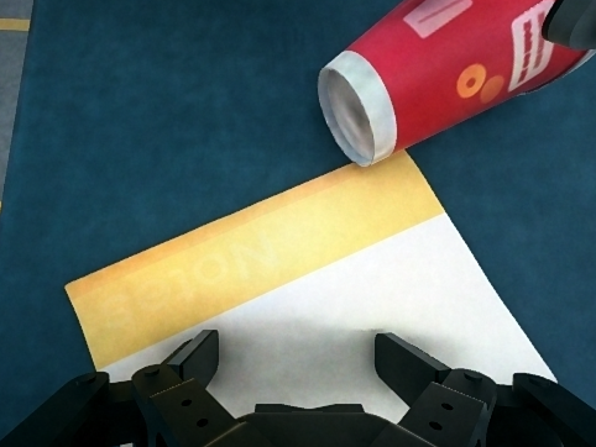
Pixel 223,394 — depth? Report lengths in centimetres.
11.7
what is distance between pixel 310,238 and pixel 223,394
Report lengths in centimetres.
9.4
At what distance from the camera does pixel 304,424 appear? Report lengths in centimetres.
5.8
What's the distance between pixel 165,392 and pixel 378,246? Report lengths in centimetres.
11.6
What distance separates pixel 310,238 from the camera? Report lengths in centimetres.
13.8
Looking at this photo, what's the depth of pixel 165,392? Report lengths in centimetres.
6.0
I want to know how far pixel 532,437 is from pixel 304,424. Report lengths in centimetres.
7.2
